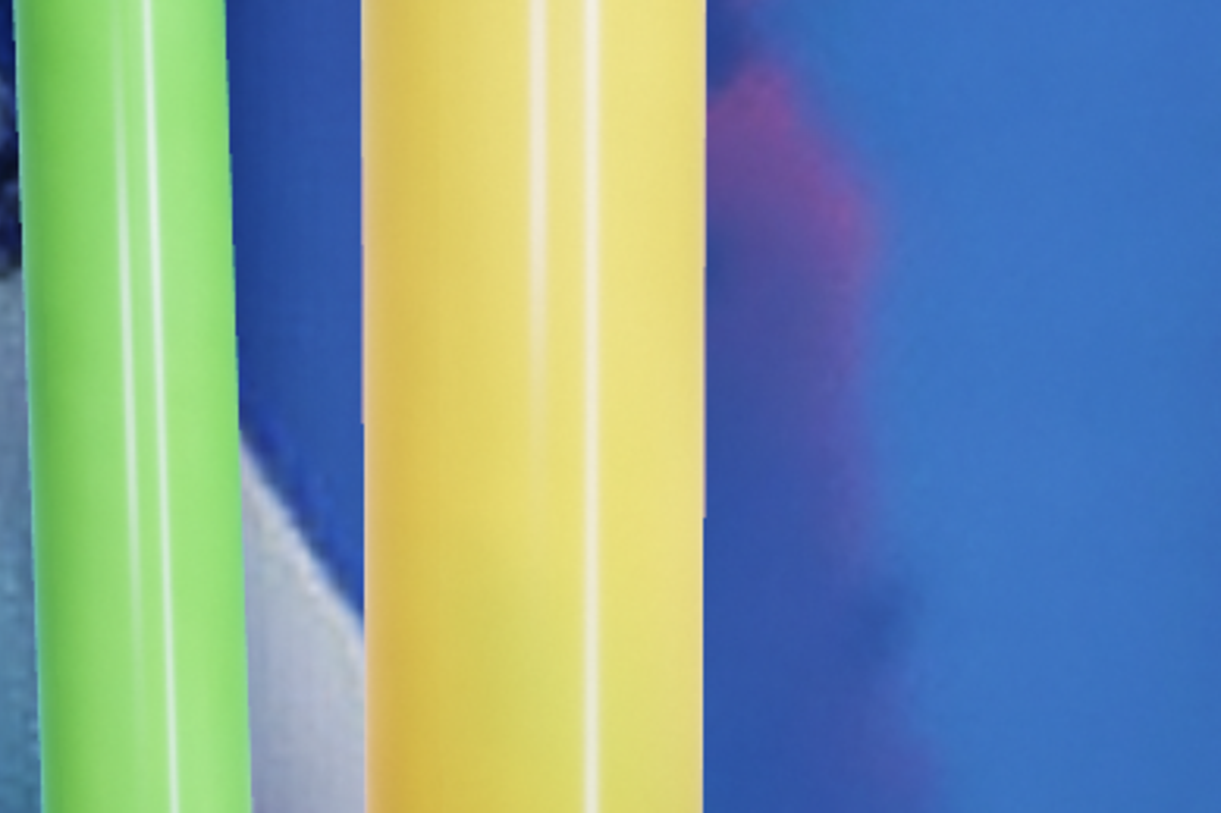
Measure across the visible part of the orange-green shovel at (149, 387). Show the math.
Actual span ≈ 1.9 cm
Endpoints: (28, 392), (238, 385)
Span in the image = √((238 − 28)² + (392 − 385)²) = 210 px
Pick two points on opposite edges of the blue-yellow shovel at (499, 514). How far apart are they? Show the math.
Actual span ≈ 1.8 cm
Endpoints: (364, 514), (703, 514)
Span in the image = 703 − 364 = 339 px
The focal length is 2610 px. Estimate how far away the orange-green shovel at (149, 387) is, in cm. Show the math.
Depth = focal length × actual span / span in the image = 2610 × 1.9 / 210 = 23.6 cm
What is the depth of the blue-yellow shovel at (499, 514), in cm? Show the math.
Depth = focal length × actual span / span in the image = 2610 × 1.8 / 339 = 13.9 cm
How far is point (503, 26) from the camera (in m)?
0.135
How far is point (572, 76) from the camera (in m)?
0.135
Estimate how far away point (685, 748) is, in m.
0.142
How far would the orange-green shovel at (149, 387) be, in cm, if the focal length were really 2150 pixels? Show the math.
Depth = focal length × actual span / span in the image = 2150 × 1.9 / 210 = 19.5 cm
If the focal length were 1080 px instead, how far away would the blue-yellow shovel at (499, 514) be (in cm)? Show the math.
Depth = focal length × actual span / span in the image = 1080 × 1.8 / 339 = 5.7 cm
